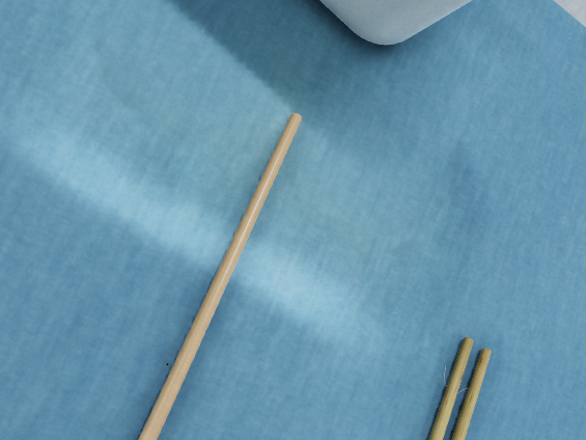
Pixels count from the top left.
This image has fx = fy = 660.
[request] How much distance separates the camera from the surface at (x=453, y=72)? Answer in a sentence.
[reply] I'd estimate 10.9 inches.
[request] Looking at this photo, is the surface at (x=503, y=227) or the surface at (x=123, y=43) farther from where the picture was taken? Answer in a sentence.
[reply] The surface at (x=503, y=227) is further.
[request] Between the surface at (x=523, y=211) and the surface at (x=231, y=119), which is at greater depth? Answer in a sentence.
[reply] The surface at (x=523, y=211) is the more distant one.
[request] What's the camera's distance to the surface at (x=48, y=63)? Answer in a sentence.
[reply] It's 8.7 inches away.
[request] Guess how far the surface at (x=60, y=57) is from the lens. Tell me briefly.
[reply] Maybe 8.8 inches.
